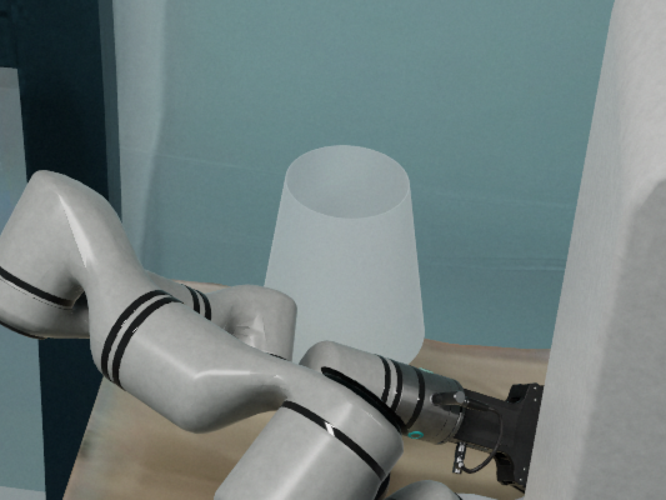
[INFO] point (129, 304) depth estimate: 1112mm.
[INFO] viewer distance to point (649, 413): 662mm.
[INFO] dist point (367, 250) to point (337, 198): 126mm.
